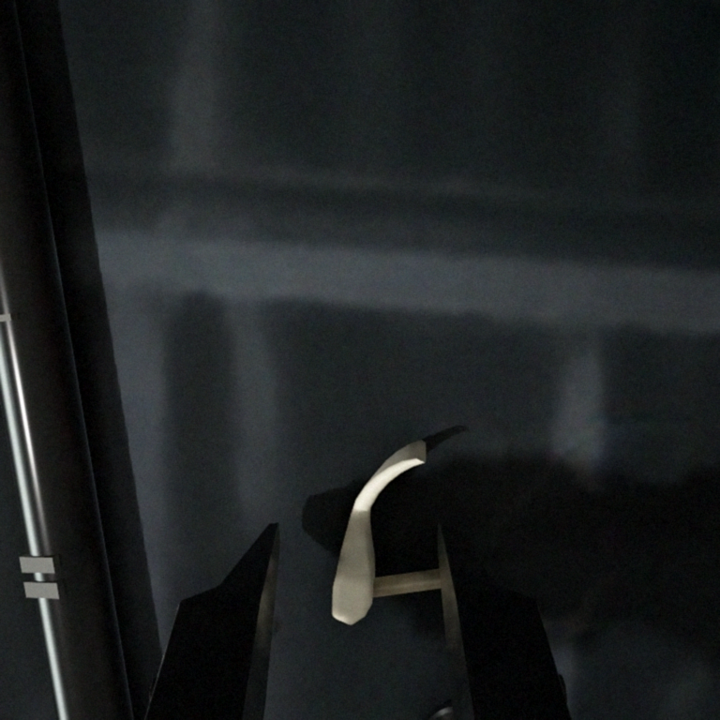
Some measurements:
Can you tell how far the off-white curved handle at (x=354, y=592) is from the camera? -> 165 mm
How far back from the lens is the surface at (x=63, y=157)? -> 169 mm
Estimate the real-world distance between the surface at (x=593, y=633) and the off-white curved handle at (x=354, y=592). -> 54 mm
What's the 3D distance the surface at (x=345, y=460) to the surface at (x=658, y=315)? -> 70 mm
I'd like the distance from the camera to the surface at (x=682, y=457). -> 176 mm
